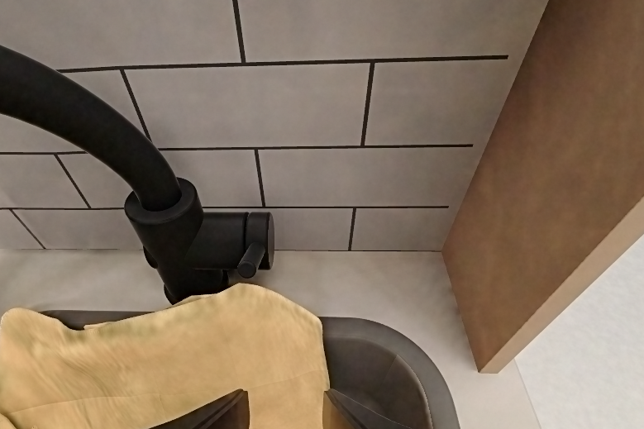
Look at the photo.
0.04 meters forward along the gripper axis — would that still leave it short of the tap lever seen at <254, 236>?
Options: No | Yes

Yes

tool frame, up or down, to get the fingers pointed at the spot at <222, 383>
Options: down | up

down

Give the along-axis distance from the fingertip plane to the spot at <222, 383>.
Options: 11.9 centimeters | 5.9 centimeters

5.9 centimeters

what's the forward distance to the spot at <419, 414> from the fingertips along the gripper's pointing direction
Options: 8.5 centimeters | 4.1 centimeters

4.1 centimeters

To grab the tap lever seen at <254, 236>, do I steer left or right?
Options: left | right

left

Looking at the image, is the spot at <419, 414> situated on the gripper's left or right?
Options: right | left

right

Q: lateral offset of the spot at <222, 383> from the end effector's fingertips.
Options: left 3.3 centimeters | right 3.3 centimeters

left 3.3 centimeters

